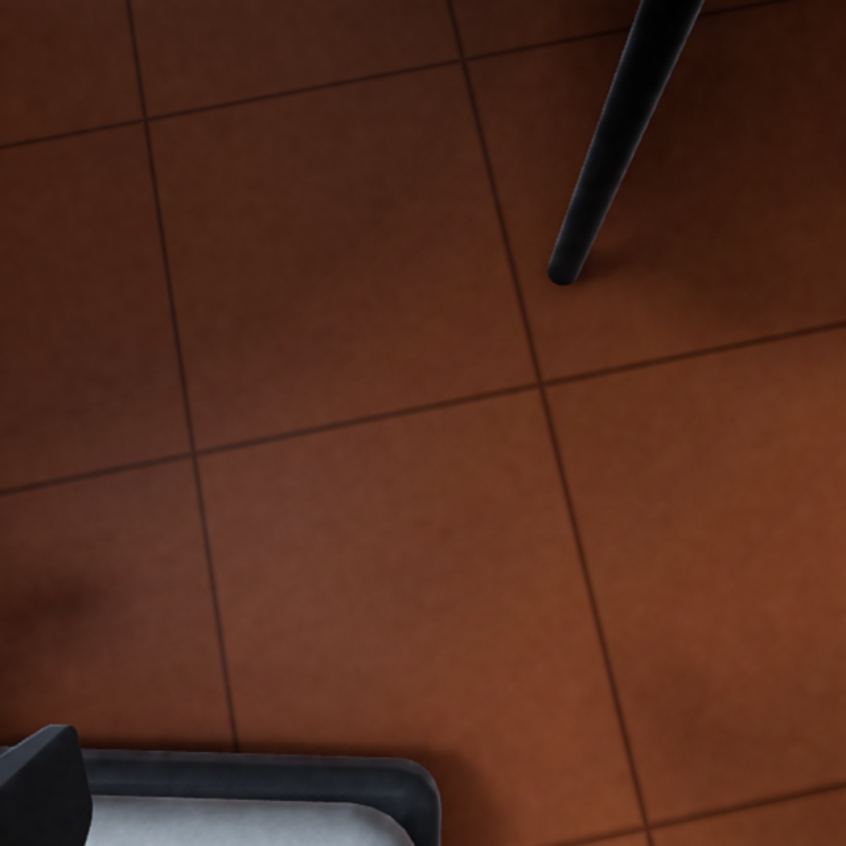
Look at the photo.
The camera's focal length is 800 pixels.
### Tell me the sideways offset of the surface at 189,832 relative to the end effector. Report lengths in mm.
115 millimetres left or so.

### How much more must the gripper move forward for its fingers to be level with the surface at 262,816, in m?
Still 0.212 metres.

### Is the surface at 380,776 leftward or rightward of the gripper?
Left, judging by the image.

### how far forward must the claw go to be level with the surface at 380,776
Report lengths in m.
0.269 metres.

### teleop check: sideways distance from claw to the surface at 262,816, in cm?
For the surface at 262,816: 8.3 centimetres left.

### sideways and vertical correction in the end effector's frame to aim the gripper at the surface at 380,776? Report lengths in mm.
It's 30 millimetres left and 287 millimetres down in the gripper's frame.

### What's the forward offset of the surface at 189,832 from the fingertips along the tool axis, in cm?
Something like 20.0 centimetres.

